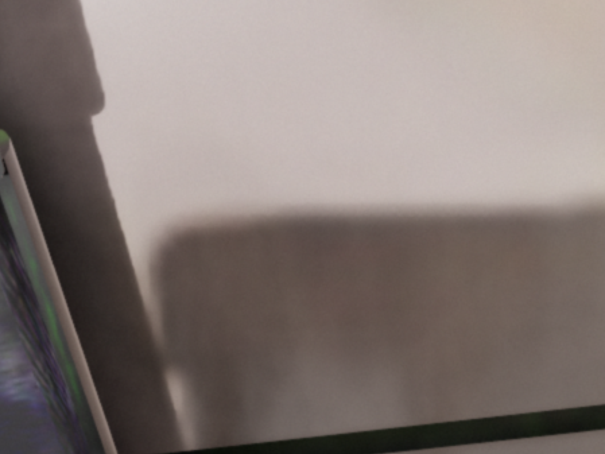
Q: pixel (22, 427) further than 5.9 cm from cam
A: yes
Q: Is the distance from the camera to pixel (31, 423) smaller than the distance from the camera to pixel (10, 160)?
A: no
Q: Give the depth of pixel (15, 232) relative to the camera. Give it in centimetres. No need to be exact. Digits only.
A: 9
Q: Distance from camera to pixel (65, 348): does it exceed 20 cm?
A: no
